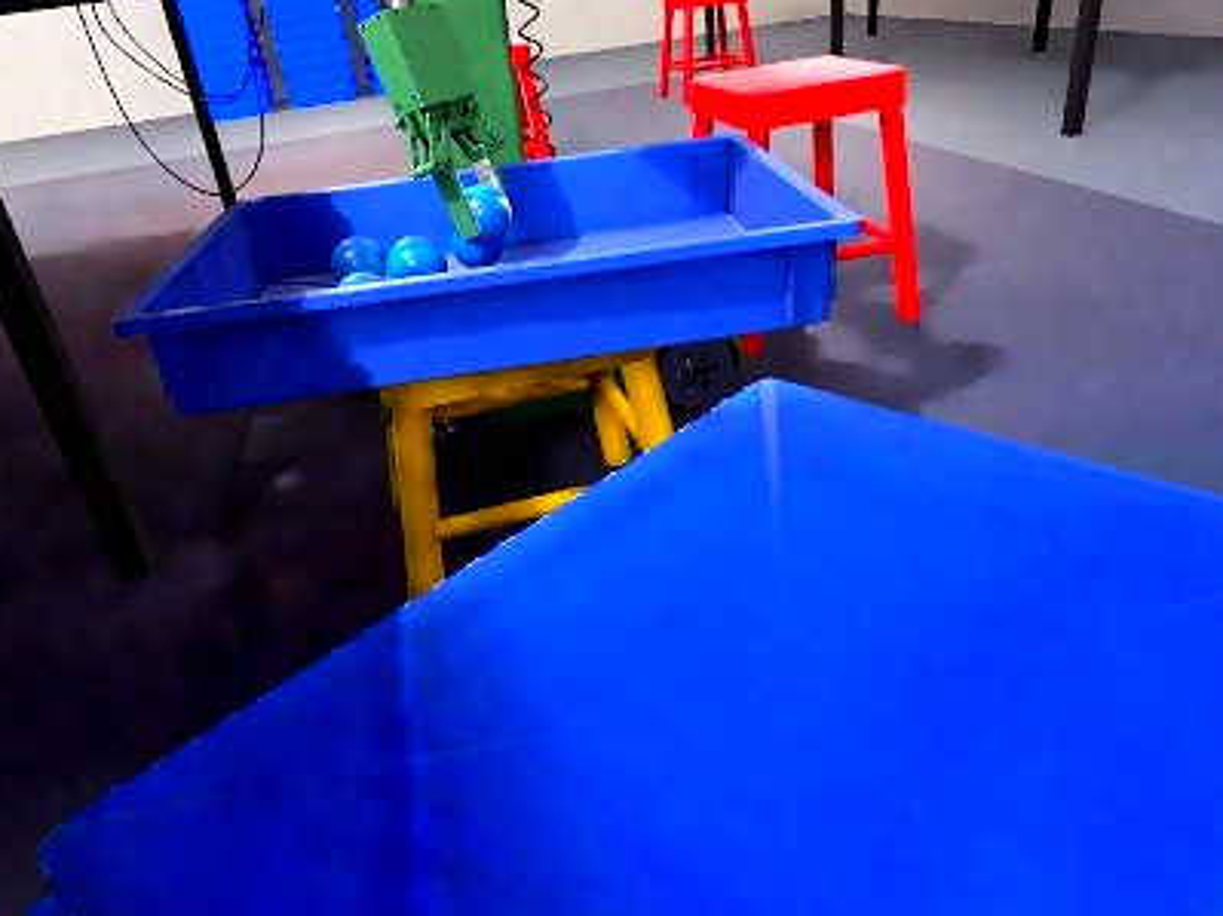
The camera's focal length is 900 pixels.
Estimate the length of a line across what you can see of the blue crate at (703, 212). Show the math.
Real size ≈ 62.1 cm
Edges: (111, 322), (858, 214)
Size in the image = √((858 - 111)² + (322 - 214)²) = 755 px
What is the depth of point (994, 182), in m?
2.36
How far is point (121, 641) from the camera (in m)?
1.09
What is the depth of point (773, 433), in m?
0.66
